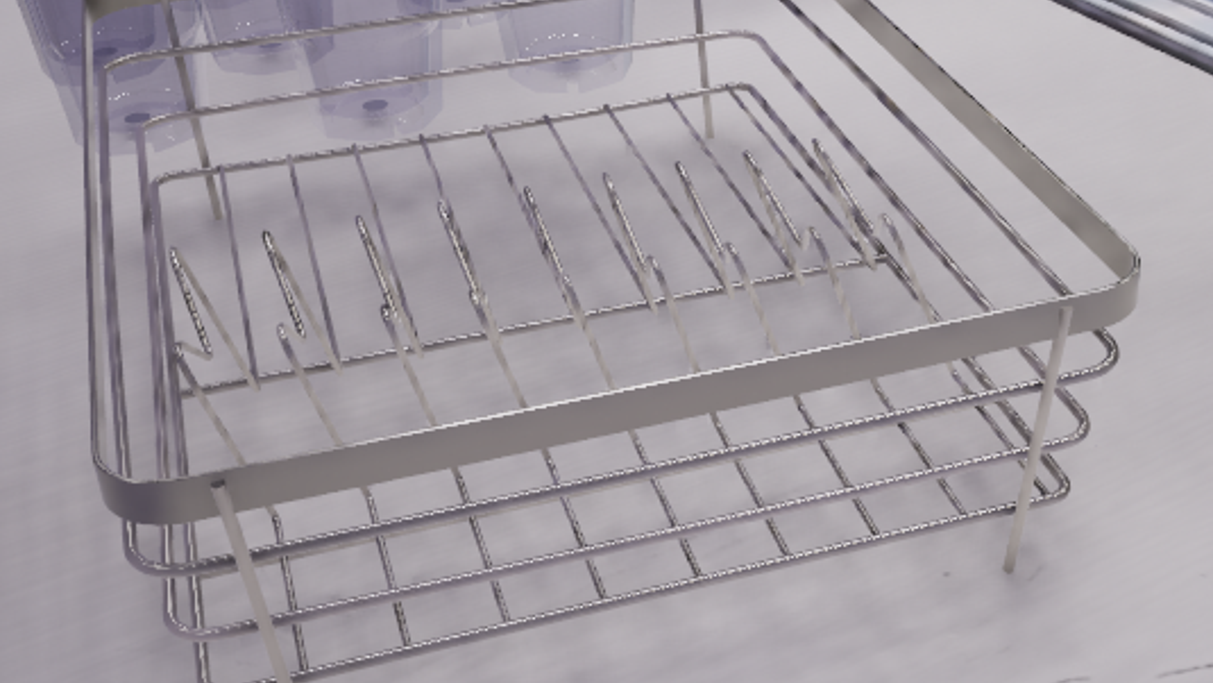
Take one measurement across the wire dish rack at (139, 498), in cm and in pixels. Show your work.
Physical size ~ 33.0 cm
Edge pixels: (88, 371), (1116, 231)
Apparent size = sqrt((1116 - 88)**2 + (371 - 231)**2) = 1037 px
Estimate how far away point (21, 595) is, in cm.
62.1
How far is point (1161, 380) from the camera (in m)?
0.72
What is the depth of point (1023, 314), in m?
0.55
